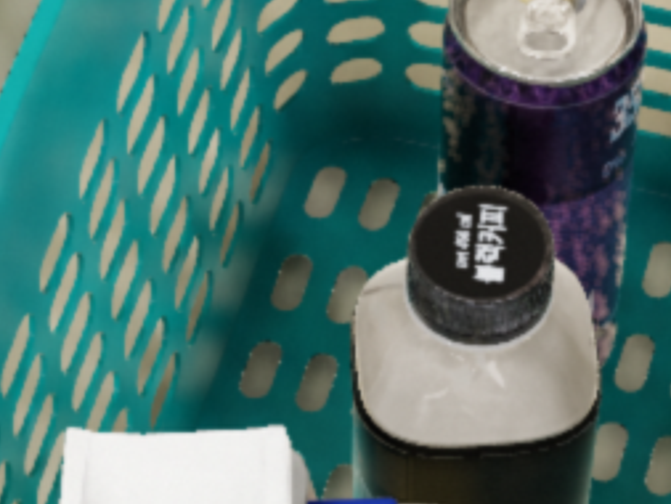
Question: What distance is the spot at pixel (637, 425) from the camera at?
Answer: About 4.0 feet.

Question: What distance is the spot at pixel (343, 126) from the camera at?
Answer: About 4.2 feet.

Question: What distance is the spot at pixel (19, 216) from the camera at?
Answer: About 3.4 feet.

